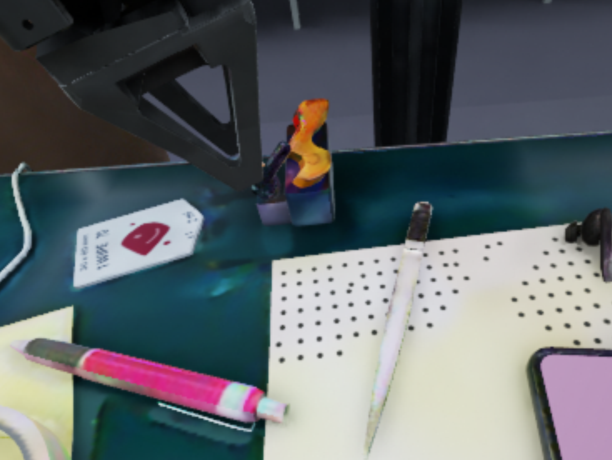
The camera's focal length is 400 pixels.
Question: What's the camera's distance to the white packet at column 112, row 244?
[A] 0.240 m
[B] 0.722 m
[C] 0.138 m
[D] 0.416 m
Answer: [A]

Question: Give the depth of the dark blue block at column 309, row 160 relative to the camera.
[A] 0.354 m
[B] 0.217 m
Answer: [B]

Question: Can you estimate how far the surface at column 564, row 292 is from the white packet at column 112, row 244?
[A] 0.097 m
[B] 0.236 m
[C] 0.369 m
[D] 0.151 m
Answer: [B]

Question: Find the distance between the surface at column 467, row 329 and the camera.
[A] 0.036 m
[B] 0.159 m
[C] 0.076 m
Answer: [B]

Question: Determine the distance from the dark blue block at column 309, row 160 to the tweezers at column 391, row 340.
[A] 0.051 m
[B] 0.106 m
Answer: [B]

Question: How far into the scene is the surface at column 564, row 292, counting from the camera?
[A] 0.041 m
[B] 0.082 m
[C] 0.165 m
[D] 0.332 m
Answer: [C]

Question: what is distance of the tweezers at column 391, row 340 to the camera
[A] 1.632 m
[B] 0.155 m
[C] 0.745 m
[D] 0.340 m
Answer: [B]

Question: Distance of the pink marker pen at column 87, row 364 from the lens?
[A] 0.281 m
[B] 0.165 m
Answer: [B]

